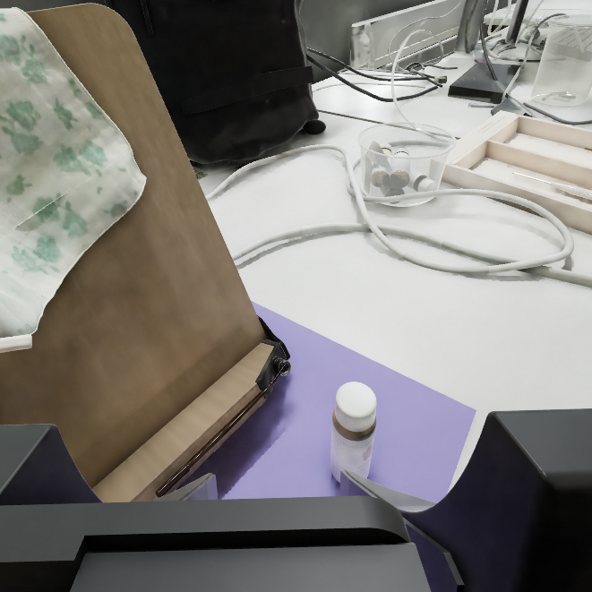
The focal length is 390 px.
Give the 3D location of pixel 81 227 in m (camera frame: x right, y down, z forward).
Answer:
(-0.118, -0.039, 0.205)

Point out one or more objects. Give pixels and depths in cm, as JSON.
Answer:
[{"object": "white cable", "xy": [356, 191], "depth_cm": 47.3}]

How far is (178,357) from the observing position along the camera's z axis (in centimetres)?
26.3

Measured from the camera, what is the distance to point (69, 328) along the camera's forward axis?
214 mm

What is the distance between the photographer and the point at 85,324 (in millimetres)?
220

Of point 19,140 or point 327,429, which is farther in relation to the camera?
point 327,429

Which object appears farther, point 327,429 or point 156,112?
point 327,429

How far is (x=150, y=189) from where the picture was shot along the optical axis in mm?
231

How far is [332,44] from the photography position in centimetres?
94.8

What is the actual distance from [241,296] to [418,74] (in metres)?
0.910

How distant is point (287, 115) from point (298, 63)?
9.6 cm

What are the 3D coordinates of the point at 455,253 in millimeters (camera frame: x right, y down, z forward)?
(167, -50, 429)

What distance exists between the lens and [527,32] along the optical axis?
3.792ft

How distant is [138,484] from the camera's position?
22.7 cm

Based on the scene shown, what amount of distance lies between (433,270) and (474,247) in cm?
6.3

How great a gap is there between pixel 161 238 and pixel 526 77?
1.018m

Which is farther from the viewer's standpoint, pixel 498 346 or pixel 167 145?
pixel 498 346

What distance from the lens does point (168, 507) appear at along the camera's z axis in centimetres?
3.9
